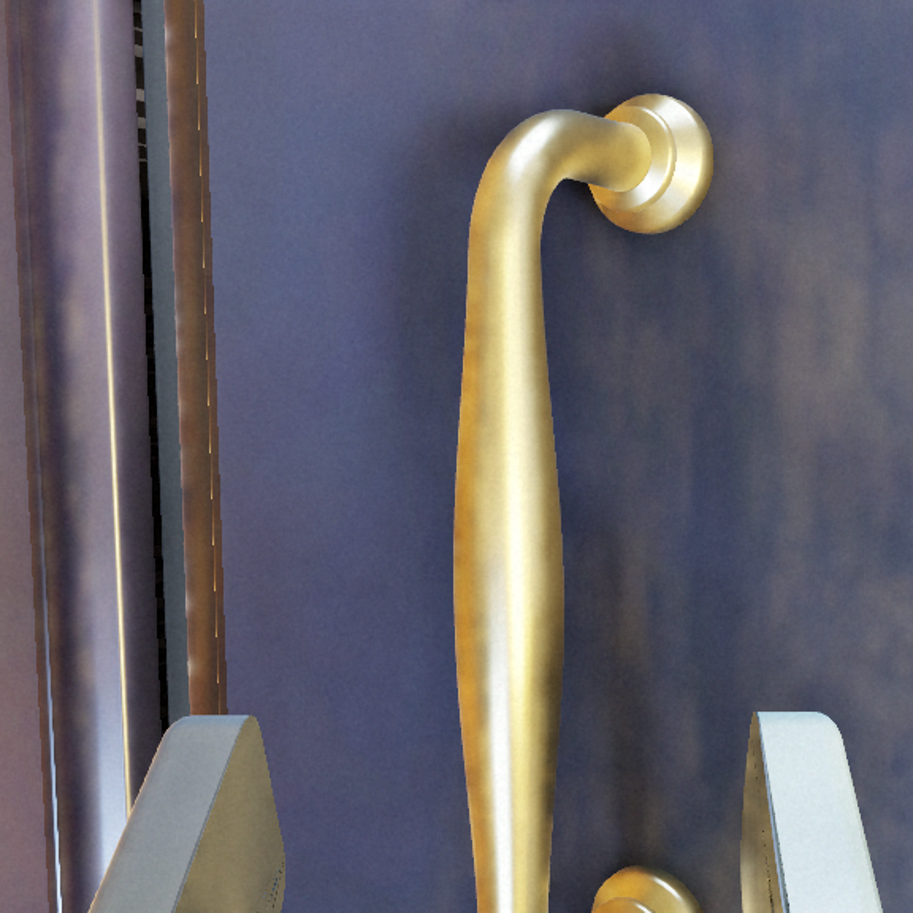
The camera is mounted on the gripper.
In this image, is the spot at [0, 829] less than 120 mm from the tips of the fingers? -> No
What's nearer the fingertips, the spot at [81, 767] or the spot at [389, 633]? -> spot at [389, 633]
